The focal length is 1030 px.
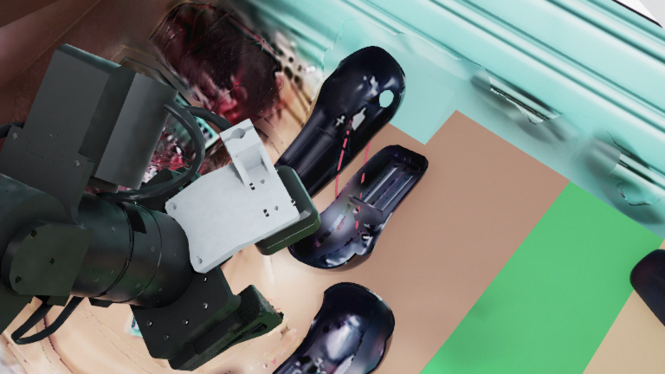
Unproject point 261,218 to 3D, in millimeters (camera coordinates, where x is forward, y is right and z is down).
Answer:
(590, -41, 18)

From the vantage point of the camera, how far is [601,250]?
83.1 cm

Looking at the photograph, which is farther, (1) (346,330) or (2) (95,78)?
(1) (346,330)

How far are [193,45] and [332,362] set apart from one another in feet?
1.104

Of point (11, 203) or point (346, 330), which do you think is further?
point (346, 330)

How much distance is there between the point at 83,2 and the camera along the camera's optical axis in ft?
3.214

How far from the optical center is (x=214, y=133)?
907mm

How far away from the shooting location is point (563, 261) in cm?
83.1

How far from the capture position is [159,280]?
58.6 cm

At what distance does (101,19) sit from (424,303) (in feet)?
1.451

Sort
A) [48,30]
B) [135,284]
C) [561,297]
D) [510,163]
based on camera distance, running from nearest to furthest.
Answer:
[135,284] → [561,297] → [510,163] → [48,30]

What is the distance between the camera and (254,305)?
0.614 m

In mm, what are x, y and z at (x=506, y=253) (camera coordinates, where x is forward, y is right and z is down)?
(840, 142, 54)

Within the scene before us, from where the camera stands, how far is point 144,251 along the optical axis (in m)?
0.569

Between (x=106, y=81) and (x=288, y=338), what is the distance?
1.240ft

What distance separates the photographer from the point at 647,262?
0.797m

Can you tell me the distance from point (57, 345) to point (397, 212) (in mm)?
307
